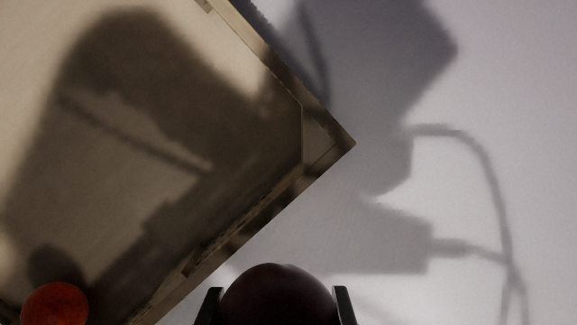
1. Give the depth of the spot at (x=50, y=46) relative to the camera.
0.238 metres
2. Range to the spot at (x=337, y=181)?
0.258 metres
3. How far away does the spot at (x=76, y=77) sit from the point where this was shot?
0.242 metres
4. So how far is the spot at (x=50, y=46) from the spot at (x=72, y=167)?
0.087 metres
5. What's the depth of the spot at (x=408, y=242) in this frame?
0.266 metres
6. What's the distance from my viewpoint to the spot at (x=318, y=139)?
0.200 metres
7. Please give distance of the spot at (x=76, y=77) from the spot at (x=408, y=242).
0.277 metres
